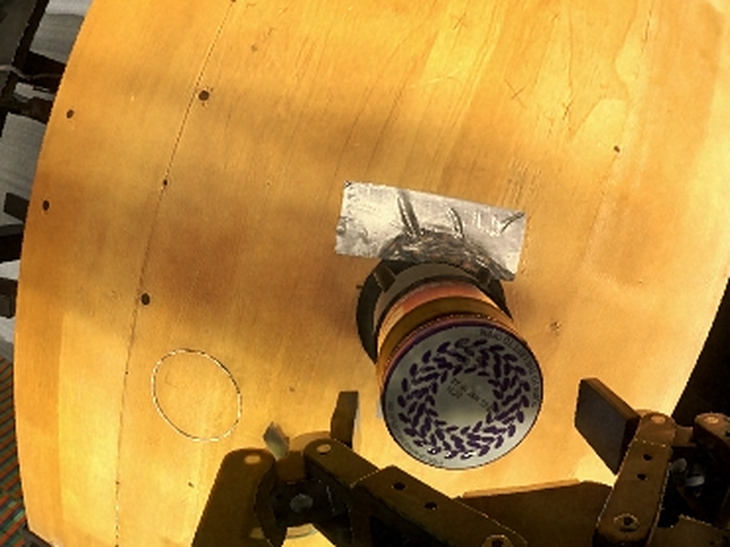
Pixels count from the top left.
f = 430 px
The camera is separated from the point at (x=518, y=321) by 11.5 inches.
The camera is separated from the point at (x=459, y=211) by 11.2 inches.
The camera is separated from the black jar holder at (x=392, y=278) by 10.7 inches.
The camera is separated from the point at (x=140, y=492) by 13.3 inches.
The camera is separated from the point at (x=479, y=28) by 10.4 inches.
